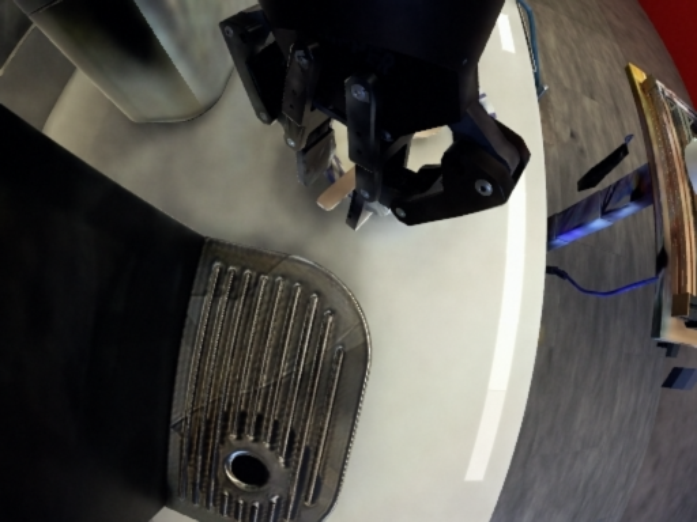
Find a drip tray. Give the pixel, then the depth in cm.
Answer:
[245, 347], 17.4 cm

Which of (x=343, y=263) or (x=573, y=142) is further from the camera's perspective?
(x=573, y=142)

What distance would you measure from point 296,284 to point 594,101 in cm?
203.8

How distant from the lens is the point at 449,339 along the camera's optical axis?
0.715 feet

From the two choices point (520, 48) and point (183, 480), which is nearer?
point (183, 480)

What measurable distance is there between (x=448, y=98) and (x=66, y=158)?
119 mm

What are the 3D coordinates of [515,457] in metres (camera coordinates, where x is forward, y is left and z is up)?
(0.976, -0.664, -0.783)

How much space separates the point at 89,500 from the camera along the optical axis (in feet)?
0.266

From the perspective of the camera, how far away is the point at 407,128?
9.8cm

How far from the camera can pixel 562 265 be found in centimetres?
111.1

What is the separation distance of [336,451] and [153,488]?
0.416 ft

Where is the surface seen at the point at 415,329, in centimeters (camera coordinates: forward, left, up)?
(21.9, -4.8, -4.9)

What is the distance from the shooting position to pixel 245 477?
0.163 meters

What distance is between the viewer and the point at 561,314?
3.532ft

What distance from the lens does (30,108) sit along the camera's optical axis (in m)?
0.223

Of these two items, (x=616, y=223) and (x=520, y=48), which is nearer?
(x=520, y=48)

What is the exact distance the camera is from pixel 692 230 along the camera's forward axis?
31.5 centimetres

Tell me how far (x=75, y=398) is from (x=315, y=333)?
130 mm
